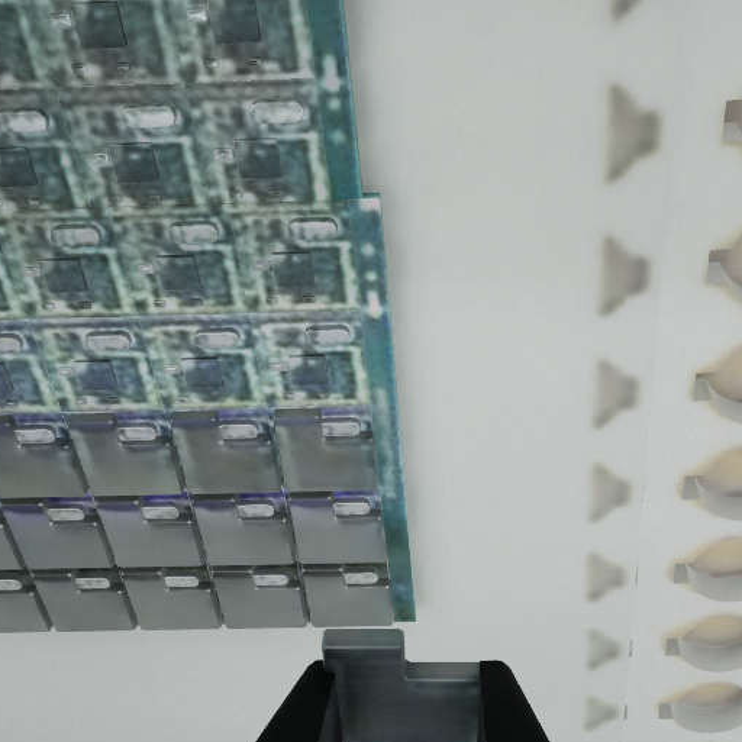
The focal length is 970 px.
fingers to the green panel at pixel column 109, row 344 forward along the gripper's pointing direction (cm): 6.9
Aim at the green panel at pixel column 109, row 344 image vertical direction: up
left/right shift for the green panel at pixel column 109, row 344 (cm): 5.5 left
